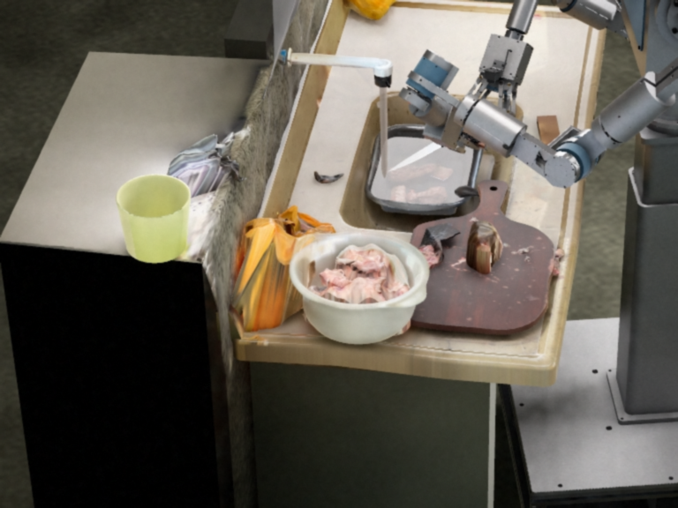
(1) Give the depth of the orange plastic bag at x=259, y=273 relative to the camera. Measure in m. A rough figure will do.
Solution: About 4.4 metres
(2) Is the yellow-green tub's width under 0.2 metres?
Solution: Yes
